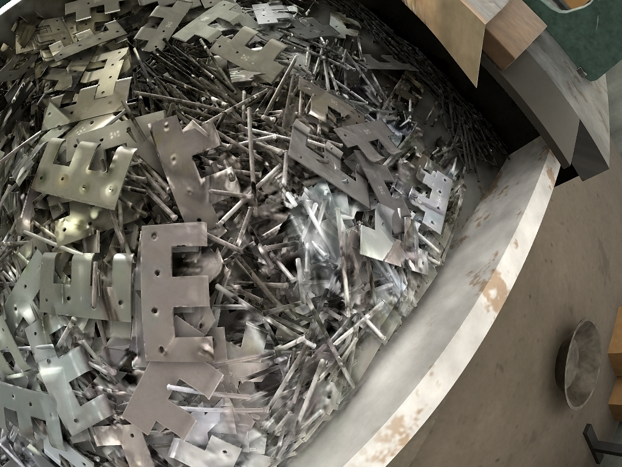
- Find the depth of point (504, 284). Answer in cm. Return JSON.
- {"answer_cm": 22.7}
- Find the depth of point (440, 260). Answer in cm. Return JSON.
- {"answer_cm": 32.8}
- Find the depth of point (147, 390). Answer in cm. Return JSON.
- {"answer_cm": 18.0}
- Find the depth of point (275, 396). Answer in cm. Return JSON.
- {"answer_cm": 21.8}
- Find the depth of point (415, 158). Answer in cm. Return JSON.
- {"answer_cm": 37.0}
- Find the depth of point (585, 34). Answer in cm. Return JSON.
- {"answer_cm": 34.1}
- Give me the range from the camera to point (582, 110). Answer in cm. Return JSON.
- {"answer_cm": 33.3}
